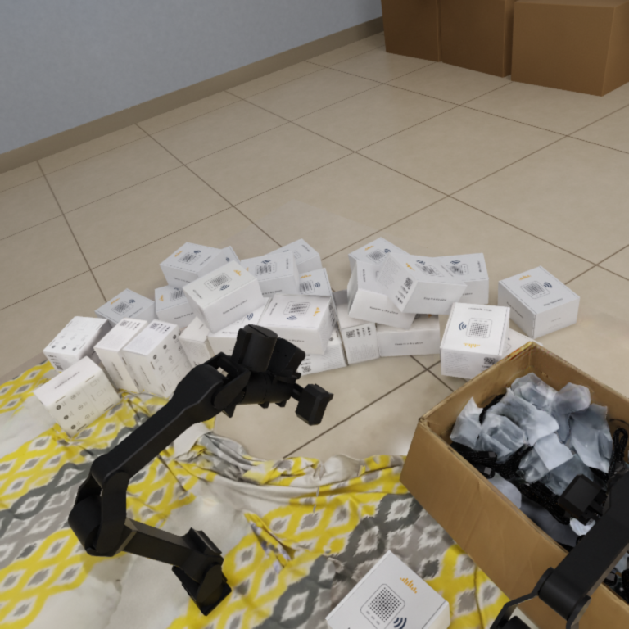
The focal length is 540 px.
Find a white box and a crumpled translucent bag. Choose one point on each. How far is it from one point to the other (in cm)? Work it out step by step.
White box: pixel (536, 297), depth ≈ 138.1 cm
Crumpled translucent bag: pixel (519, 409), depth ≈ 108.9 cm
Difference in the image plane ≈ 28.0 cm
Depth difference = 138.1 - 108.9 = 29.2 cm
Straight-line distance = sqrt(difference in the image plane^2 + depth difference^2) = sqrt(28.0^2 + 29.2^2) = 40.5 cm
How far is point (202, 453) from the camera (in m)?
1.280
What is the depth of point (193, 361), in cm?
151.1
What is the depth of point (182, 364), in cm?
150.2
